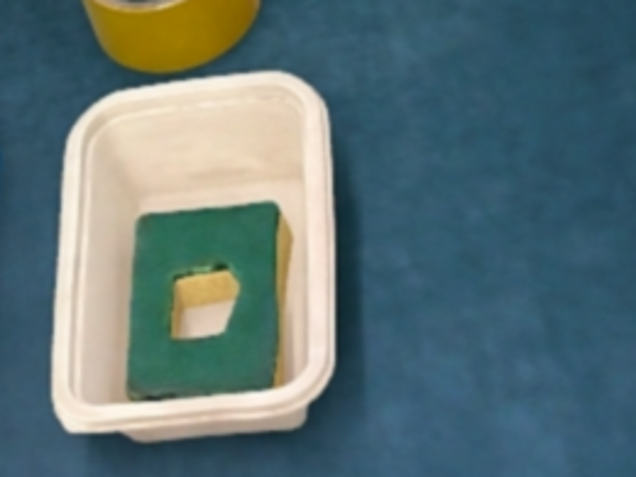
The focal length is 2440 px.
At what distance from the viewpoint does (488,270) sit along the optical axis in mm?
1145

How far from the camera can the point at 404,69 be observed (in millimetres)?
1221

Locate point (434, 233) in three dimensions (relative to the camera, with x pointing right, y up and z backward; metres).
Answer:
(0.055, 0.002, -1.162)

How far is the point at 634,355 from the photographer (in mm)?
1105

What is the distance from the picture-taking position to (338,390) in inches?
44.19

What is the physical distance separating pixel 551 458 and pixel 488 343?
0.067m

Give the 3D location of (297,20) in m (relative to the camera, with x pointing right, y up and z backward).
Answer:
(-0.011, 0.112, -1.252)

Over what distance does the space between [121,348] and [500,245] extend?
184 mm

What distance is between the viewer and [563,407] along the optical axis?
1097 mm

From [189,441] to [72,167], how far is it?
0.141 meters

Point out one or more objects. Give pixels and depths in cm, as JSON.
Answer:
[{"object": "yellow tape roll", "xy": [204, 30], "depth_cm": 122.7}, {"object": "beige plastic box", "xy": [167, 160], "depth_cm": 118.4}]

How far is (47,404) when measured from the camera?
1.147 meters

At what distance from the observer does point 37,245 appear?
3.939ft

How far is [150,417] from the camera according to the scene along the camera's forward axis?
1.060 metres

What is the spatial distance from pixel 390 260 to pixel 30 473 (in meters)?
0.197
